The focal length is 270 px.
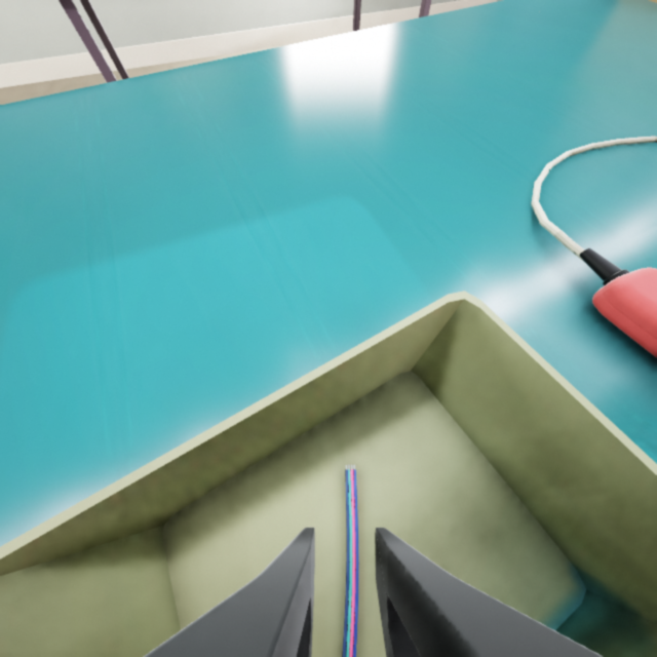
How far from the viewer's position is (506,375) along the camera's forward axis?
0.299 ft

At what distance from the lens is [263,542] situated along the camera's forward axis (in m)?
0.12

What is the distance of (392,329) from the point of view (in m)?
0.08

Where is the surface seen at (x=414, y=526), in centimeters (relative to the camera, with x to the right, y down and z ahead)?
(3.8, 8.9, 11.9)

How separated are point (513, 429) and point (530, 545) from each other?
0.193 ft

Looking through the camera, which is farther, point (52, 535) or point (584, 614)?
point (584, 614)

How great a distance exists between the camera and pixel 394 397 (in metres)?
0.15

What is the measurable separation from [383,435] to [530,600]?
8.1 cm

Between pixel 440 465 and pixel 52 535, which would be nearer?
pixel 52 535

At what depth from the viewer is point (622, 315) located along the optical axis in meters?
0.15

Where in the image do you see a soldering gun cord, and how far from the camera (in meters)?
(568, 241), 0.181 meters

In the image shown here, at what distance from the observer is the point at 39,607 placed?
0.221 ft

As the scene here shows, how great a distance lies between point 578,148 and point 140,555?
0.43 meters

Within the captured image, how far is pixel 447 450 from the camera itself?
0.13 meters

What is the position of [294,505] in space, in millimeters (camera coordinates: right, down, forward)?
(-16, 82, 124)

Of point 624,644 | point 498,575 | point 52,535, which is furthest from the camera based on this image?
point 498,575

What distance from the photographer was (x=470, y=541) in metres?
0.12

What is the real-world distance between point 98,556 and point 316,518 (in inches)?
3.10
